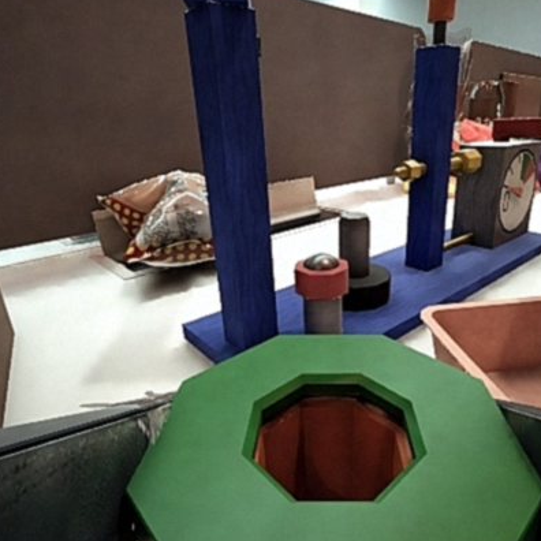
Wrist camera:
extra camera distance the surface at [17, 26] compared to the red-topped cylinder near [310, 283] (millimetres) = 221
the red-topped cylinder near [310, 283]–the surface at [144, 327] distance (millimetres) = 164
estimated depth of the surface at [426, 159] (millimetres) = 329
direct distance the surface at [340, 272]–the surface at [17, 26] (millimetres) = 455
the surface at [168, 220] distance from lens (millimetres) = 406
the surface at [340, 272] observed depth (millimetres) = 232
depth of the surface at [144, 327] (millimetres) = 334
